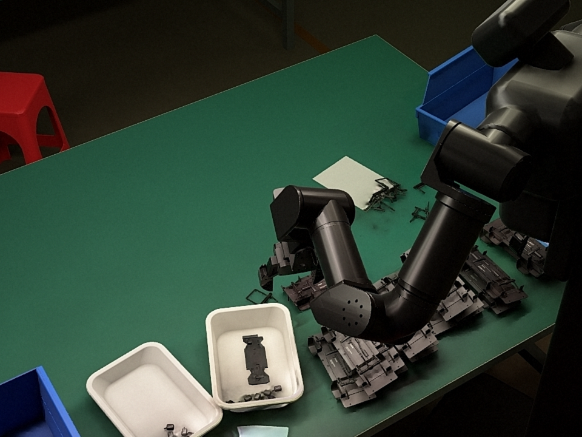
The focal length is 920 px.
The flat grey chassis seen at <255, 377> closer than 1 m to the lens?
No.
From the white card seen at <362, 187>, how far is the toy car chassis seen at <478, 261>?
0.41 m.
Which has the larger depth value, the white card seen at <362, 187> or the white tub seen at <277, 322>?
The white card.
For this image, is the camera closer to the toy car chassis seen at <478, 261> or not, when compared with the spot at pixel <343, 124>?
Yes.
